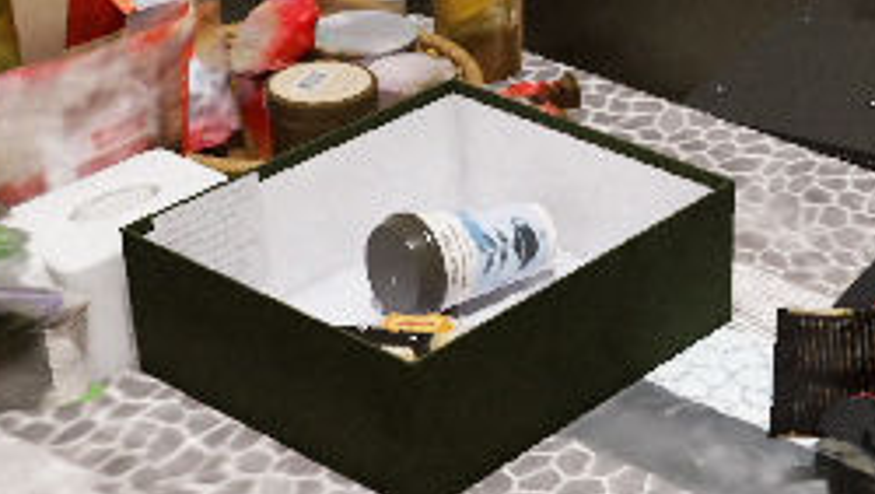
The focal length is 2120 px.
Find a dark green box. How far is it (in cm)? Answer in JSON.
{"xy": [554, 352], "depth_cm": 144.9}
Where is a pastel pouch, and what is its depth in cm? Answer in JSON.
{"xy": [12, 331], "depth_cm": 146.1}
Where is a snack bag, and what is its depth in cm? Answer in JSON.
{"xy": [68, 141], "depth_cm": 156.4}
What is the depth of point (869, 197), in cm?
180.1
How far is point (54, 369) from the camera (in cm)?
148.6
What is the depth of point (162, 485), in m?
1.42
